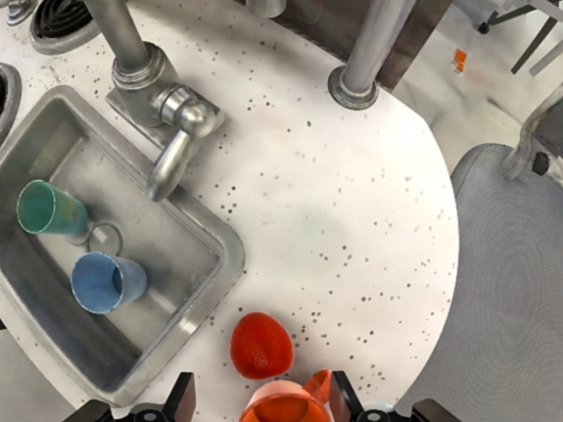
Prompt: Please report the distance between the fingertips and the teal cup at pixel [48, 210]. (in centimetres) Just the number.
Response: 26.3

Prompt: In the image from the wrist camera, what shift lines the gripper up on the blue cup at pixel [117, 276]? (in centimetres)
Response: left: 14.0 and up: 1.9

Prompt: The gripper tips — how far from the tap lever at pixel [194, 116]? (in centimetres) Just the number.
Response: 15.6

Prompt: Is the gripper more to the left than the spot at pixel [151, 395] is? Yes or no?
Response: no

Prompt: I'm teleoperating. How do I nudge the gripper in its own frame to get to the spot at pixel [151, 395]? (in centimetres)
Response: left: 8.3, down: 5.5 and forward: 5.7

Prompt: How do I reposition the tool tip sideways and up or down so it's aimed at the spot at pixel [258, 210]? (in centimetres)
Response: left: 0.2 and up: 8.9

